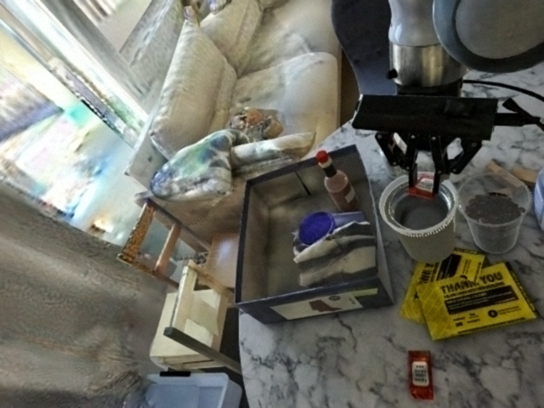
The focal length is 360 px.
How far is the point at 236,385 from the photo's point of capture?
1443 millimetres

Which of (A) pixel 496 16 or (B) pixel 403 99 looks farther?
(B) pixel 403 99

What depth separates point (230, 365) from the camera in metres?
1.38

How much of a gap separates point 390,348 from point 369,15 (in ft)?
4.37

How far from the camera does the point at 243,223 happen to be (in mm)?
781

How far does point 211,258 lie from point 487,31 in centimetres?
144.7

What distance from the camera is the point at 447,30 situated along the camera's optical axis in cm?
27.4

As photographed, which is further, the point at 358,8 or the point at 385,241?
the point at 358,8

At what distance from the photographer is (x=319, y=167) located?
0.81m

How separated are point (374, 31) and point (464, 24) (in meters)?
1.39

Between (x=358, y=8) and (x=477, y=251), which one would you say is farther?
(x=358, y=8)

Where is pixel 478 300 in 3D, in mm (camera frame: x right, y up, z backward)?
(331, -154, -573)

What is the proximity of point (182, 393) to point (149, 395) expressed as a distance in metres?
0.18

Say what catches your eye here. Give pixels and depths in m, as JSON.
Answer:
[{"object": "yellow packet", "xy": [472, 264], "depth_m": 0.616}, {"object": "clear plastic cup", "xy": [480, 213], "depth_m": 0.540}, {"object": "plastic tub", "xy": [434, 248], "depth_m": 0.589}, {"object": "red sachet", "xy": [421, 184], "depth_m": 0.539}]

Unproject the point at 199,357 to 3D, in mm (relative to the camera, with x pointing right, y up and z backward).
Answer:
(-270, -569, -1330)

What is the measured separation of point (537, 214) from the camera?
23.59 inches

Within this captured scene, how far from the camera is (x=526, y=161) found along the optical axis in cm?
68.2

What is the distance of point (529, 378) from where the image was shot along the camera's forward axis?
50.1 centimetres
